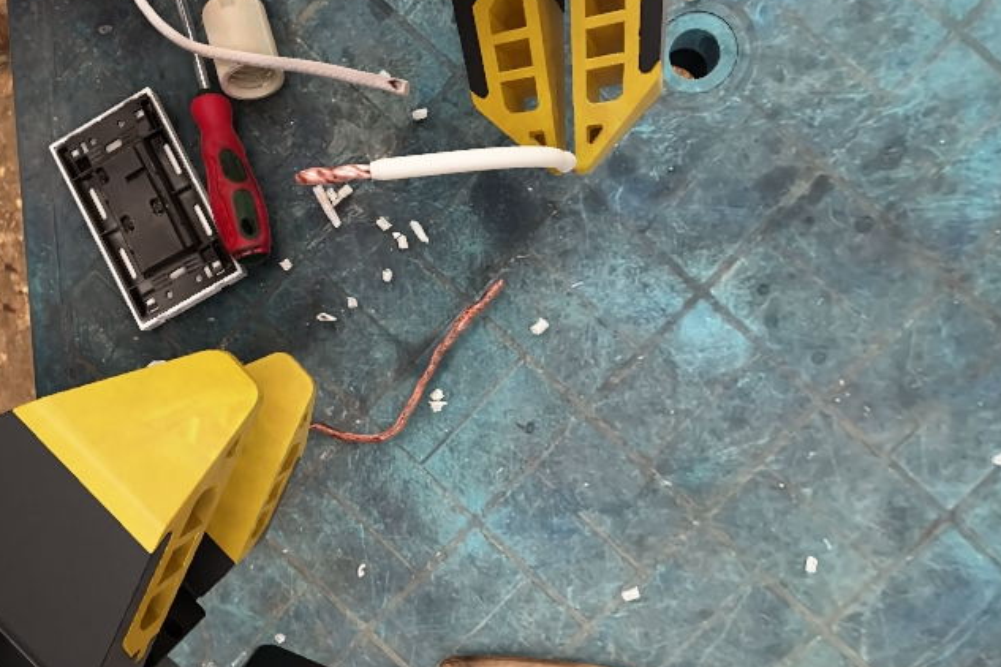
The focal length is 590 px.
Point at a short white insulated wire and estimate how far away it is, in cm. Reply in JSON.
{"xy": [430, 165], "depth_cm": 15.9}
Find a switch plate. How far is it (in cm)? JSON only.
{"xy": [130, 141], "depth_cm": 34.7}
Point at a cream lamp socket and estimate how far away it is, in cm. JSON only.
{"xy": [228, 18], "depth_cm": 31.1}
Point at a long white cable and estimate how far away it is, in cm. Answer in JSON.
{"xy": [247, 57], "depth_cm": 30.0}
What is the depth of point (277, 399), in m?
0.174
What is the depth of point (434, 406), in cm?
34.4
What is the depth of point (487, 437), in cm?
34.4
